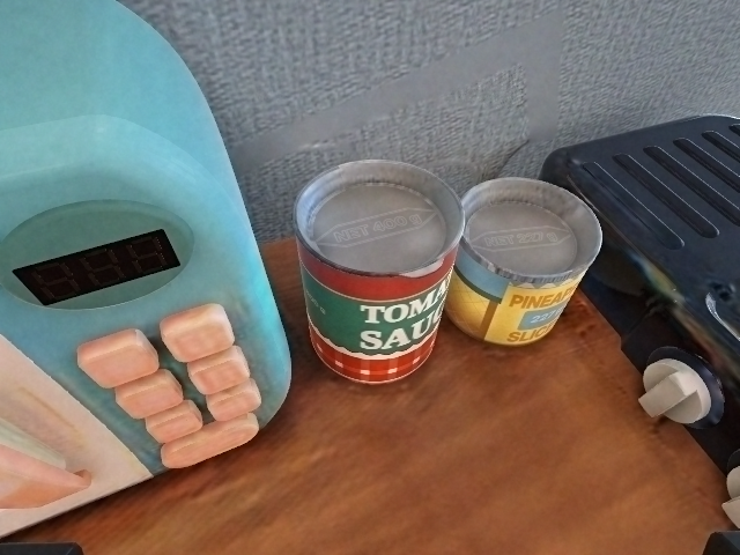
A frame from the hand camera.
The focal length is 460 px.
The stove knob at column 671, row 377 is how far from the camera? Measure in meters. -> 0.195 m
What distance separates the surface at column 142, row 234 from the camera? Measure in meters. -> 0.101 m
Distance of the tomato sauce can at column 361, row 318 from the lens? Measure in meters. -> 0.180 m
Is it the surface at column 75, row 103 or the surface at column 227, row 500 that's farther from the camera? -> The surface at column 227, row 500
Compare the surface at column 306, row 475 with the surface at column 95, row 429: which one is closer to the camera? -> The surface at column 95, row 429
For the surface at column 137, row 224 and the surface at column 6, row 503, whose distance to the camera is larger? -> The surface at column 6, row 503
What is the Euclidean distance between the tomato sauce can at column 361, row 318 and the stove knob at column 671, row 377? Measure in meters. -> 0.134 m
